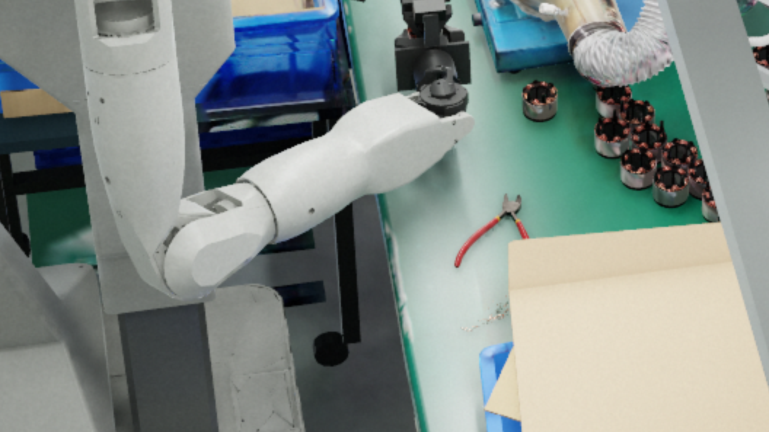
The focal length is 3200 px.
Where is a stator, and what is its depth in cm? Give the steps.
Pixel: (666, 197)
Endpoints: (670, 165), (670, 208)
Apparent size = 208 - 165 = 43 px
Real size ≈ 5.8 cm
Distance = focal length · real size / apparent size = 3200 · 5.8 / 43 = 431.6 cm
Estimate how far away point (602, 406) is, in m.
3.929
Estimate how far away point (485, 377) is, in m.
3.966
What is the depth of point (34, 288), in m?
4.478
